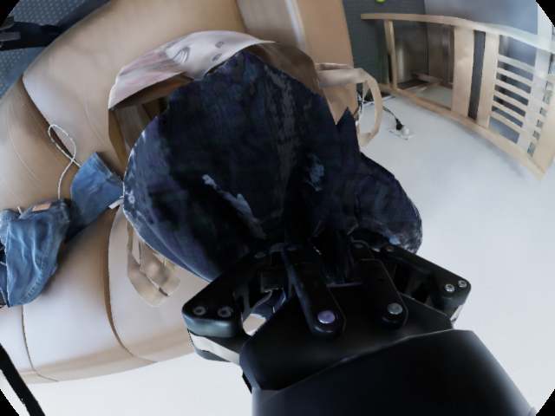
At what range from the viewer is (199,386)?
0.393 meters

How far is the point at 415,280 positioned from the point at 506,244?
63.4 centimetres

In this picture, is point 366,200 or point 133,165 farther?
point 366,200

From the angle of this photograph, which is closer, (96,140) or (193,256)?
(193,256)

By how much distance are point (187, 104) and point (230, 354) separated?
121 mm

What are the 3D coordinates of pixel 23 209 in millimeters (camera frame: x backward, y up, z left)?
(-386, -4, 779)

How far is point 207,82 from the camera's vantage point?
0.394 ft

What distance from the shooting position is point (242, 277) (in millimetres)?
97

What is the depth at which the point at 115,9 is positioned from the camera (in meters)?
0.277

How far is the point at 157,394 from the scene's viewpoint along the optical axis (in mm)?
383

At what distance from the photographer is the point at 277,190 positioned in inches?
5.64

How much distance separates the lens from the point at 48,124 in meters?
0.364

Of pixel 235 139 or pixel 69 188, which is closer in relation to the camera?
pixel 235 139

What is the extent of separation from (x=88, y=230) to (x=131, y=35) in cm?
57.1

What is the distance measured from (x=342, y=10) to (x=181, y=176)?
387 millimetres

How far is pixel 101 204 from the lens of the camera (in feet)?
1.807

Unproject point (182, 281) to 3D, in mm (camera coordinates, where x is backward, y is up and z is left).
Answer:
(-399, -141, 183)
